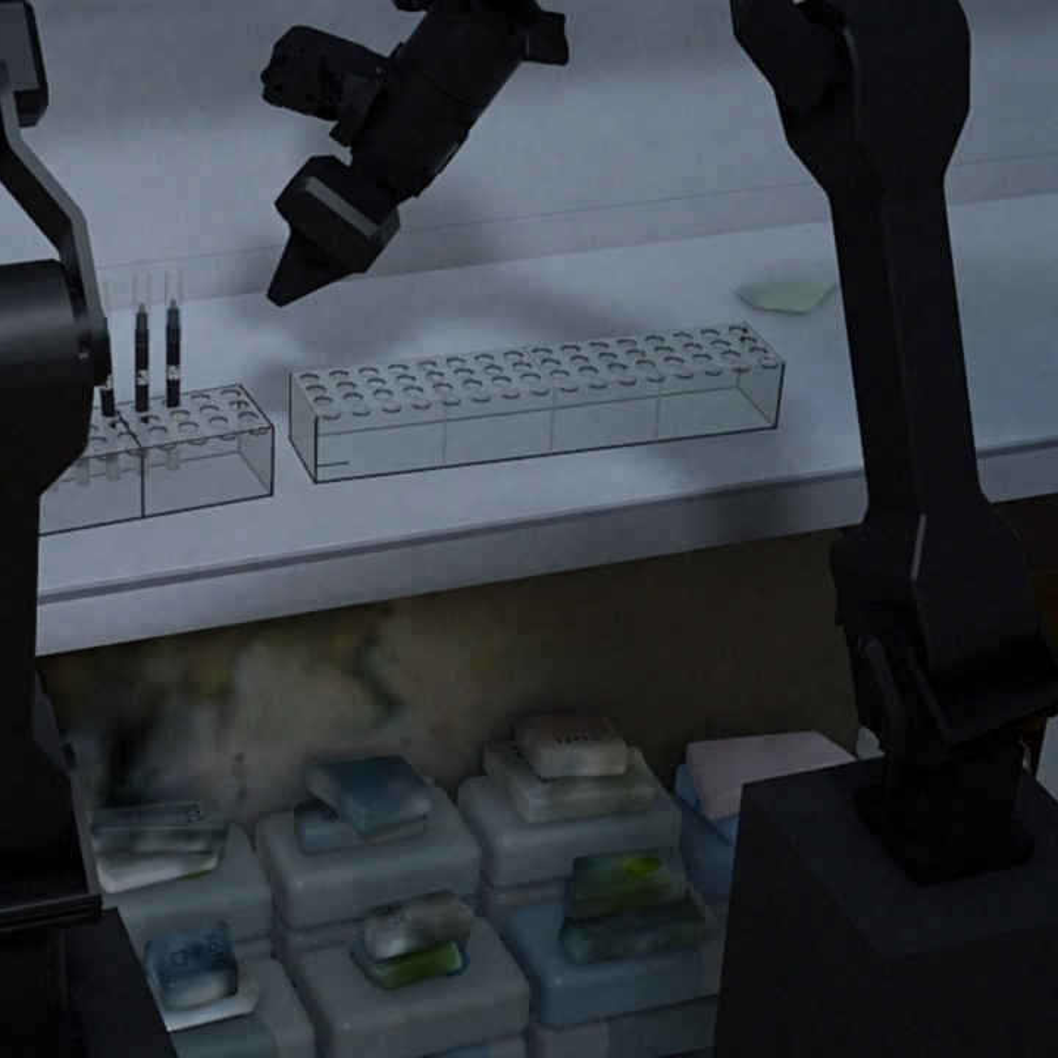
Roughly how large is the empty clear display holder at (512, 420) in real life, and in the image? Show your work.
Actual size ≈ 31.0 cm
Edge pixels: (289, 429), (782, 374)
Apparent size = √((782 − 289)² + (429 − 374)²) = 496 px
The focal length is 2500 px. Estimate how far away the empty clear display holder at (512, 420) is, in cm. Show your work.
Distance from the camera = focal length × actual size ÷ apparent size = 2500 × 31.0 ÷ 496 = 156.2 cm
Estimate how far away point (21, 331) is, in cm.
82.4
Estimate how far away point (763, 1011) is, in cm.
125.8
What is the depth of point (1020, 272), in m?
1.775
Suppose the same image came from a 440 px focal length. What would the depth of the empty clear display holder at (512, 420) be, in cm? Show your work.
Distance from the camera = focal length × actual size ÷ apparent size = 440 × 31.0 ÷ 496 = 27.5 cm
